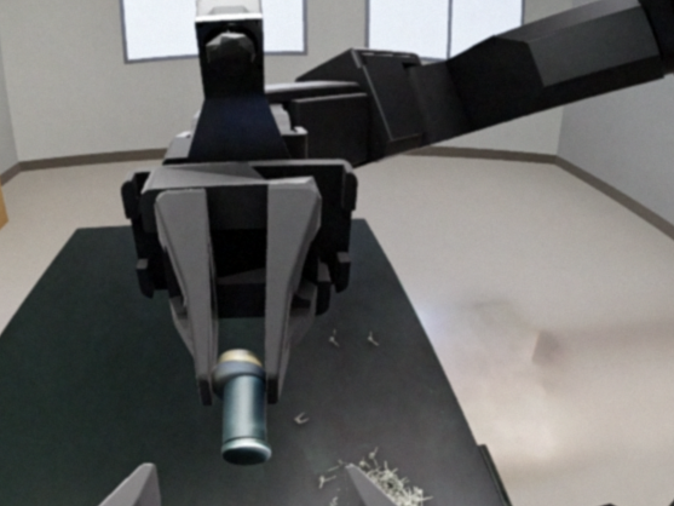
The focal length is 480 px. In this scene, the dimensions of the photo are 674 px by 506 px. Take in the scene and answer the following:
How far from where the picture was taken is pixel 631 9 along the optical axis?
34.4 cm

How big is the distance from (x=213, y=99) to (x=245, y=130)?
0.062 ft

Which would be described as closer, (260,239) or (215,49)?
(215,49)

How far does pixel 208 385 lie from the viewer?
13.7 centimetres

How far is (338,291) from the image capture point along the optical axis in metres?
0.237

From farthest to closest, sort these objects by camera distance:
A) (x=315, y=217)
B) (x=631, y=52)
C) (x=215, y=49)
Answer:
(x=631, y=52) > (x=315, y=217) > (x=215, y=49)

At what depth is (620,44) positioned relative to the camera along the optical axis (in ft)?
1.179

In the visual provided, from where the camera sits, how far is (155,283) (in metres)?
0.227

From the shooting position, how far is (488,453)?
447 mm

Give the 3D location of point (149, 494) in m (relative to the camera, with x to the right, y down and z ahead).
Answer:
(-0.036, 0.049, 0.083)

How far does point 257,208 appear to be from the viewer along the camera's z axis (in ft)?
0.623

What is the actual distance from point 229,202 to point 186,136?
0.275 feet

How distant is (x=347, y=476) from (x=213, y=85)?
0.505 ft

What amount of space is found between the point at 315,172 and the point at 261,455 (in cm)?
12.3

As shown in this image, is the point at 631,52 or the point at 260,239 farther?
the point at 631,52

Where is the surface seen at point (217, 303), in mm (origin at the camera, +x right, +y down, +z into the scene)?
(-54, 23, 213)

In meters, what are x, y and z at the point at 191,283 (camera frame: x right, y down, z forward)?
(-0.047, 0.010, 0.153)

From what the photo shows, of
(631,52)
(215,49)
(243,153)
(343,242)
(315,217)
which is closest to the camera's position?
(215,49)

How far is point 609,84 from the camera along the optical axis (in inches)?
15.28

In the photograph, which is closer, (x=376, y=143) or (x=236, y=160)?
(x=236, y=160)

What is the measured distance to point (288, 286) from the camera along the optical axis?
158mm

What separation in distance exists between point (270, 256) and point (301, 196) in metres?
0.030

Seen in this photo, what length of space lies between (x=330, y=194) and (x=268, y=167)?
1.22 inches
